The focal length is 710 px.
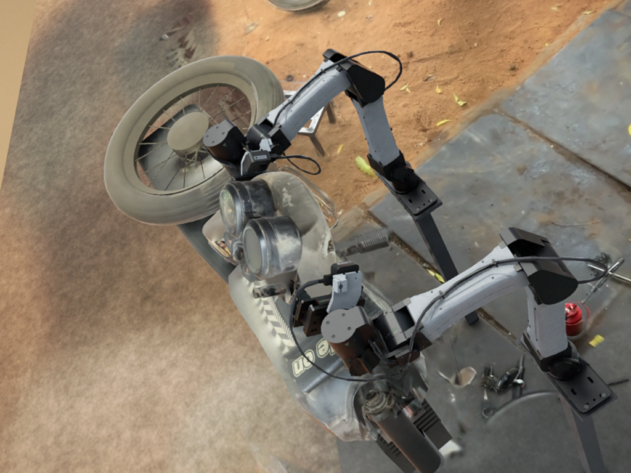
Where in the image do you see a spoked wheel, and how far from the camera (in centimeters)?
(124, 152), 206.6 centimeters

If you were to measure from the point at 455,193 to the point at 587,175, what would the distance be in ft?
1.559

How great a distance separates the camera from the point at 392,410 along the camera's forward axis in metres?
1.328

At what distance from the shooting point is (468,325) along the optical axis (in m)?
2.396

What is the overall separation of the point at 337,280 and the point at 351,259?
1.622 metres

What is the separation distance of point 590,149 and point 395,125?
2.655ft

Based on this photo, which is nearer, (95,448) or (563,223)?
(563,223)

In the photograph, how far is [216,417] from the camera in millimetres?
2584

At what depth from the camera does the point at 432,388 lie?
2323mm

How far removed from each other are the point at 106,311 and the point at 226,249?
161.0 cm

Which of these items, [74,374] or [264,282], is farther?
[74,374]

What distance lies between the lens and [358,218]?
9.285 ft

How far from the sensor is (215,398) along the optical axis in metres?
2.628

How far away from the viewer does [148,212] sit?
186.9 cm

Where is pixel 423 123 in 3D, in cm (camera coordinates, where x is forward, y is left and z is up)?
(297.0, -45.1, 47.2)

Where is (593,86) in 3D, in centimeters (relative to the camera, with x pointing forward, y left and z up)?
(273.2, -106.9, 57.6)

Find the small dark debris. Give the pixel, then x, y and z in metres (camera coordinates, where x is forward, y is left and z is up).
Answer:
(495, 384), at (2.225, -0.562, -0.462)

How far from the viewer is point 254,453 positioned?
2.446 metres

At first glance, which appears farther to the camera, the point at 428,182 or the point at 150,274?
the point at 150,274
